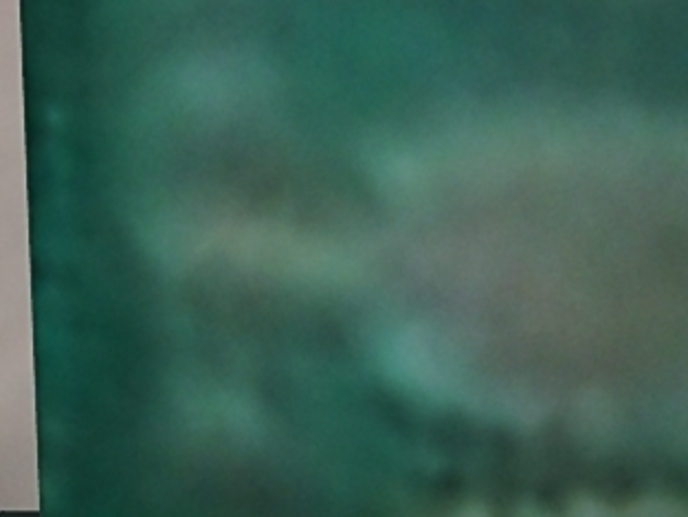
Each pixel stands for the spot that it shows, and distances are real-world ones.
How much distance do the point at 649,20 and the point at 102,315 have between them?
0.05 meters

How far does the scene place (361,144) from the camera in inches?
5.13

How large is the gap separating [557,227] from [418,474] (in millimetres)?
22

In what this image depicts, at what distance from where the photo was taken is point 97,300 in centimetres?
13.5

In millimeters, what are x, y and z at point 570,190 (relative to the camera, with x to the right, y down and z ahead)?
(18, -5, 127)

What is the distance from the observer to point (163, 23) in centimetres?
13.4

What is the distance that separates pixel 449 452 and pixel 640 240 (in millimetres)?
22

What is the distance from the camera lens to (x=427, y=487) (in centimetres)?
13.0

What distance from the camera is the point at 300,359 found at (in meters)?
0.13

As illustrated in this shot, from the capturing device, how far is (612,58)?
0.413 ft

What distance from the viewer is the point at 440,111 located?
12.9 centimetres

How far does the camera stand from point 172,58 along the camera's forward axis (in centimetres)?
13.3

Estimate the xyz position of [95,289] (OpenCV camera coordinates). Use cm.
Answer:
(-2.0, 0.3, 13.5)

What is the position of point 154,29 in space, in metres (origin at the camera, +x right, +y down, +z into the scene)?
(-0.015, -0.019, 0.134)

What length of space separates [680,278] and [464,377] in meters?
0.02

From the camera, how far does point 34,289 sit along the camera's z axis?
0.14 metres
